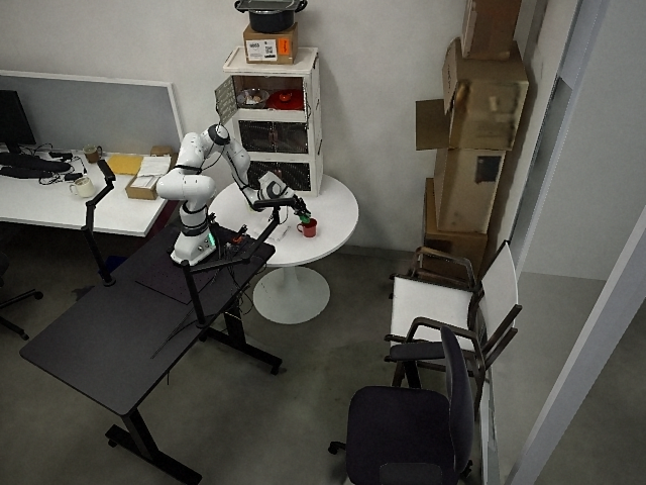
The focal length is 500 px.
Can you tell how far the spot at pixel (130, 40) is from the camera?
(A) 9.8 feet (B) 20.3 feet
A
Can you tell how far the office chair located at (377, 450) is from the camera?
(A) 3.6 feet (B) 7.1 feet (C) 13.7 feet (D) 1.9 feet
B
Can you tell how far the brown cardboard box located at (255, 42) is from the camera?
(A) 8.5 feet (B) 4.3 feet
A
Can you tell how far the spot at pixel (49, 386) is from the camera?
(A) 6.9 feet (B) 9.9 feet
B
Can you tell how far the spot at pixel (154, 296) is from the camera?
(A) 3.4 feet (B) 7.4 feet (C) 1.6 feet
B
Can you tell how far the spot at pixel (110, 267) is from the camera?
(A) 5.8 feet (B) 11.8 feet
B
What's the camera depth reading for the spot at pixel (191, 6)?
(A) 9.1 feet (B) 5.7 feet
A
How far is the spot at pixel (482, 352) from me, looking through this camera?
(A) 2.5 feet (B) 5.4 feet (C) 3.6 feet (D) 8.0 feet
D
